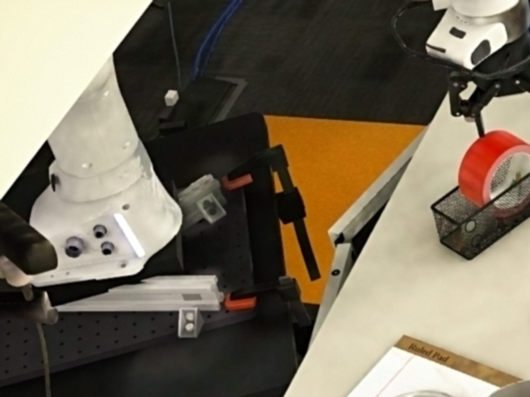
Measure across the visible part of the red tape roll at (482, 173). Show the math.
True size ≈ 10.0 cm
Opposite edges: (459, 187), (523, 141)
Apparent size = √((523 − 459)² + (187 − 141)²) = 79 px
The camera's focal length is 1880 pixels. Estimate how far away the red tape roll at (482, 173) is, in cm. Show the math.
Depth = focal length × true size ÷ apparent size = 1880 × 10.0 ÷ 79 = 238.0 cm
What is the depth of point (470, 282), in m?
2.317
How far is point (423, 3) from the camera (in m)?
2.281
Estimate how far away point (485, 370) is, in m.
2.187
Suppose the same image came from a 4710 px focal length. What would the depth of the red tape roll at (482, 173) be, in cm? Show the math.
Depth = focal length × true size ÷ apparent size = 4710 × 10.0 ÷ 79 = 596.2 cm
